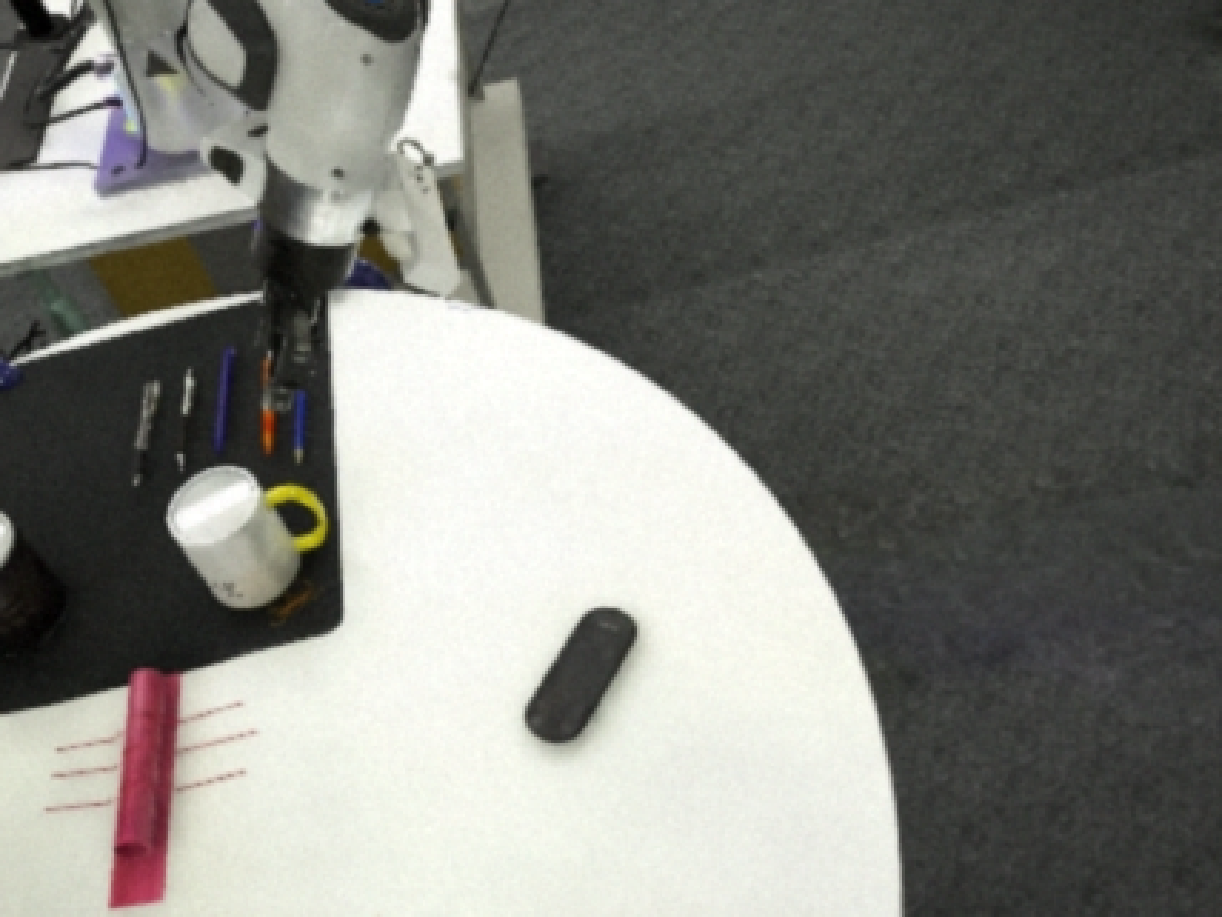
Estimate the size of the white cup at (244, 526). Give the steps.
Real size ≈ 11.7 cm
Opposite edges: (195, 477), (293, 575)
Apparent size = √((293 − 195)² + (575 − 477)²) = 139 px
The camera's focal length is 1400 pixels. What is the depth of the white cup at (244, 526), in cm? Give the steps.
Distance from the camera = focal length × real size / apparent size = 1400 × 11.7 / 139 = 117.8 cm
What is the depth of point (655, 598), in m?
1.11
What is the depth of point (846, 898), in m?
0.92
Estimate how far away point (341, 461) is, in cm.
128.3
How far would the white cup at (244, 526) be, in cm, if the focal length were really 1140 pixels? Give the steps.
Distance from the camera = focal length × real size / apparent size = 1140 × 11.7 / 139 = 96.0 cm
